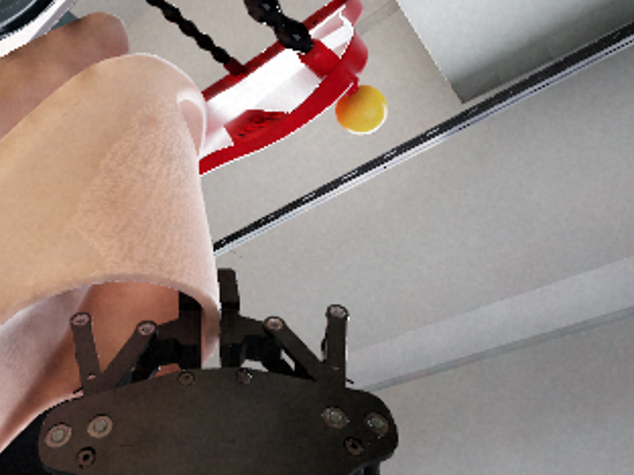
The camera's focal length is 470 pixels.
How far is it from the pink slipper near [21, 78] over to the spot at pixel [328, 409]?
20.8 cm
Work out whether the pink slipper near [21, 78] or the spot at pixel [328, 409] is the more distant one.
The pink slipper near [21, 78]
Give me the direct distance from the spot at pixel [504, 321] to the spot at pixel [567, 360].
22.1 cm
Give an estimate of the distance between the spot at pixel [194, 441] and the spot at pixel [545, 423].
196.8 cm
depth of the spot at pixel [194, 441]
12.0 cm
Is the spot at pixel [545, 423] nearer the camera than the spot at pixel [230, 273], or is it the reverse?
The spot at pixel [230, 273]
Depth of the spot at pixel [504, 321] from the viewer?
189.9 cm
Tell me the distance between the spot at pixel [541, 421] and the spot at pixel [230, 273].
193.0 cm
